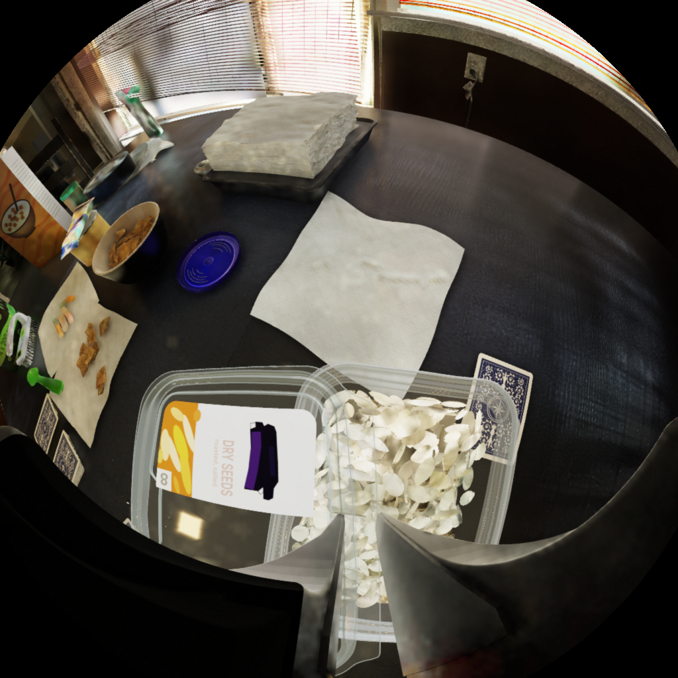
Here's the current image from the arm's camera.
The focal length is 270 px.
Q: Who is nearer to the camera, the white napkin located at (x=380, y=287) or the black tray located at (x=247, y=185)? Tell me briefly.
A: the white napkin
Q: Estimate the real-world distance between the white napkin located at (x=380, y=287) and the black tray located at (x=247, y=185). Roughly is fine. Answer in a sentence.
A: My estimate is 9in.
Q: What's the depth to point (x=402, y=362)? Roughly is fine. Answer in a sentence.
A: It's about 9in away.
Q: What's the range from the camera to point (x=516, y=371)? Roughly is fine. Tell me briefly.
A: Estimated at 8in.
